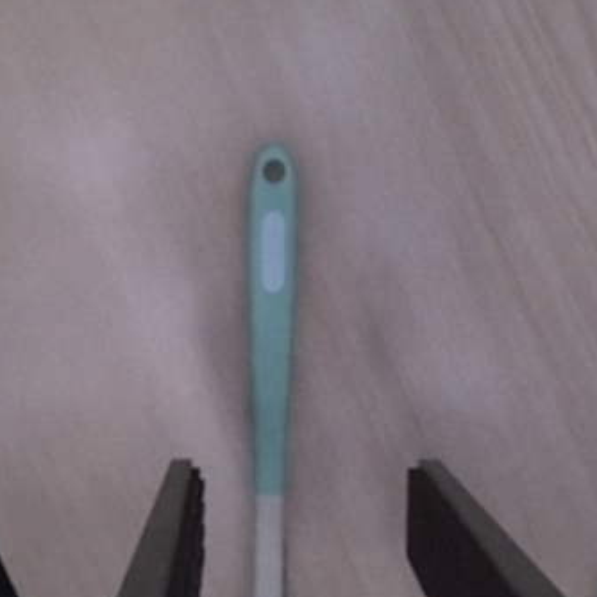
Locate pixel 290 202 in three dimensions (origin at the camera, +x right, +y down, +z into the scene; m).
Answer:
(-0.004, -0.031, 0.096)

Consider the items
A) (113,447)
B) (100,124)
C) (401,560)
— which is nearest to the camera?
(100,124)

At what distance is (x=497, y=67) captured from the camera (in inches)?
4.09

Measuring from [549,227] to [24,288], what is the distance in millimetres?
169

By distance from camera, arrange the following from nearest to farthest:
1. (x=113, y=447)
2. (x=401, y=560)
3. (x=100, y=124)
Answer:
(x=100, y=124) → (x=113, y=447) → (x=401, y=560)

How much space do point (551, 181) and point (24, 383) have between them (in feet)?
0.594

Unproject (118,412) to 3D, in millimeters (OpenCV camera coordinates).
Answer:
(-61, 33, 111)

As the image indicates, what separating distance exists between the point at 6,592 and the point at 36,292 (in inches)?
14.40

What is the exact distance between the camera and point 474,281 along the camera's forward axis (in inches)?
4.79

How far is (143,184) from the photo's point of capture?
0.304ft

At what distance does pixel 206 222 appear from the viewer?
0.100 meters

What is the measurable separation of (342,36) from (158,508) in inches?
5.02

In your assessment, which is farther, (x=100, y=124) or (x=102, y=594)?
(x=102, y=594)

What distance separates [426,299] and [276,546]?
89mm

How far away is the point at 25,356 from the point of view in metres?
0.101

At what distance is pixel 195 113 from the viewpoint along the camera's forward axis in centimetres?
9.0

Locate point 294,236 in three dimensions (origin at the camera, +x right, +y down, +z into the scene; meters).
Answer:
(-0.004, -0.022, 0.100)

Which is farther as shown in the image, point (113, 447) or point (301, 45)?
point (113, 447)

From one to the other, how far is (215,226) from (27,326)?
68 mm

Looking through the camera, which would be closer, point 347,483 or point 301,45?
point 301,45

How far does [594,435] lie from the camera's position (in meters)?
0.143

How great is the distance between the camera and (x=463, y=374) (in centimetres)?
13.0

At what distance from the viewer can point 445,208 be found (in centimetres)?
11.3
